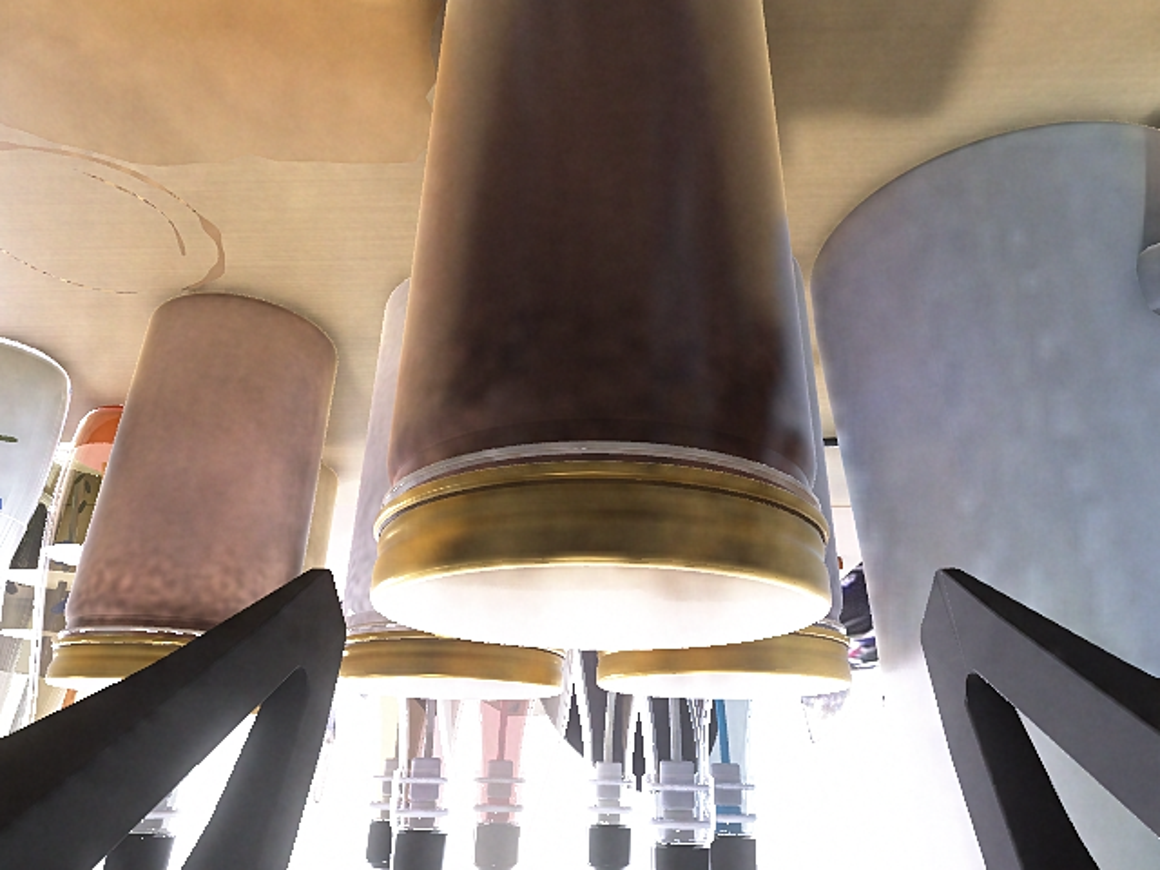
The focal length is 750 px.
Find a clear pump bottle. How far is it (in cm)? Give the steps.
Position in the image: (686, 823)
Edge pixels: (645, 772), (708, 770)
Size in the image = sqrt((708 - 645)^2 + (772 - 770)^2) = 63 px
Physical size: about 3.1 cm
Distance = focal length * physical size / size in the image = 750 * 3.1 / 63 = 36.9 cm
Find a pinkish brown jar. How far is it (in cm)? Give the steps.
Position in the image: (229, 490)
Edge pixels: (169, 637), (267, 301)
Size in the image = sqrt((267 - 169)^2 + (637 - 301)^2) = 350 px
Physical size: about 15.2 cm
Distance = focal length * physical size / size in the image = 750 * 15.2 / 350 = 32.6 cm
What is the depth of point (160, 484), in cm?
30.6
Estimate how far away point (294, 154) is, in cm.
27.0
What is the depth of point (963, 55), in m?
0.228
